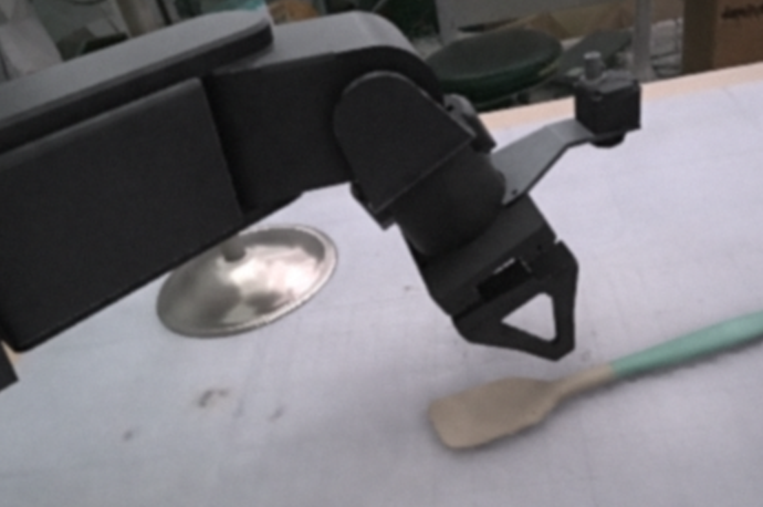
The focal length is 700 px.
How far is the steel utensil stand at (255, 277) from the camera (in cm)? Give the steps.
Physical size ≈ 14.9 cm
Edge pixels: (166, 327), (329, 237)
Size in pixels = sqrt((329 - 166)^2 + (327 - 237)^2) = 186 px
Distance from the camera = focal length * physical size / size in pixels = 700 * 14.9 / 186 = 56.1 cm
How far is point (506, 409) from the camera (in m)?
0.388
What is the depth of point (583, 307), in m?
0.454
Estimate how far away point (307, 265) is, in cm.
54.8
